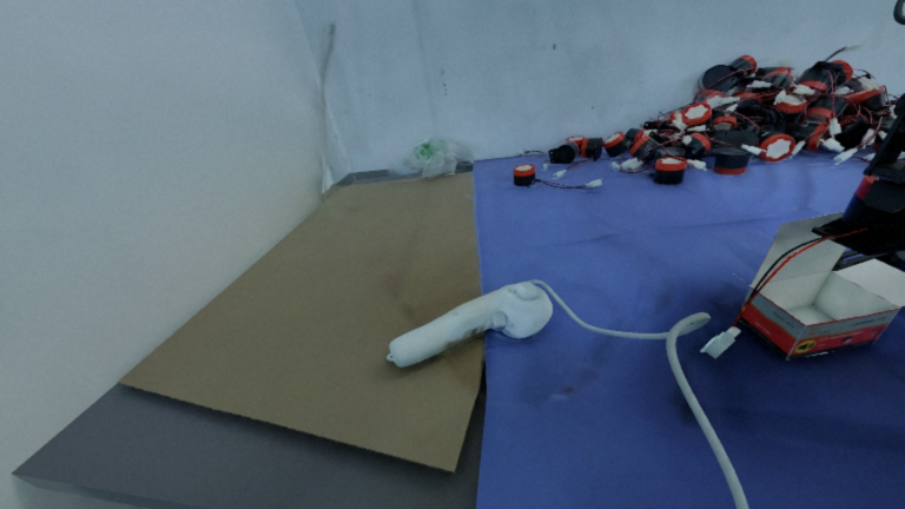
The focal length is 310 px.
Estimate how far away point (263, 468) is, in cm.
29.7
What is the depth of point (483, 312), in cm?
34.9
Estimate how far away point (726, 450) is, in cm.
23.9
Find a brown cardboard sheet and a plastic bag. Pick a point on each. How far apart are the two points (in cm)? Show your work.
Brown cardboard sheet: at (283, 352), depth ~ 40.0 cm
Plastic bag: at (435, 164), depth ~ 87.8 cm
Offset across the image ~ 41.5 cm
Depth offset = 87.8 - 40.0 = 47.8 cm
Total distance = sqrt(offset across the image**2 + depth offset**2) = sqrt(41.5**2 + 47.8**2) = 63.3 cm
